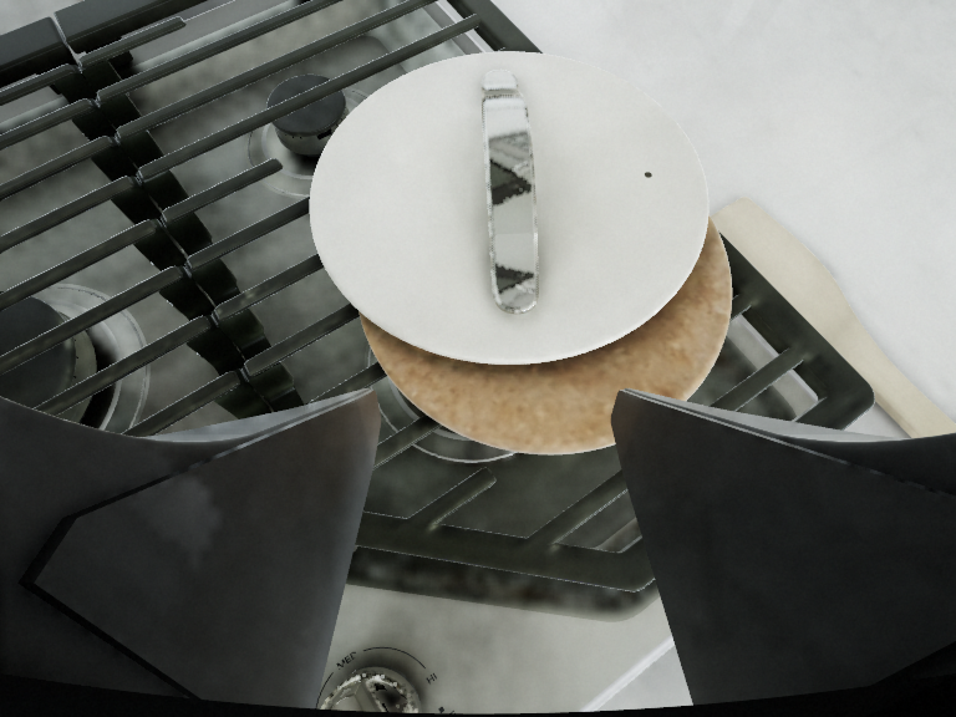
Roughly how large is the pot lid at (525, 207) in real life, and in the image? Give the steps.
Physical size: about 19.7 cm
Edge pixels: (310, 207), (708, 207)
Size in pixels = 708 - 310 = 398 px
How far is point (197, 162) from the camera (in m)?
0.373
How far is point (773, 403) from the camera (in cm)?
28.0
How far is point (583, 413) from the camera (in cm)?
22.6
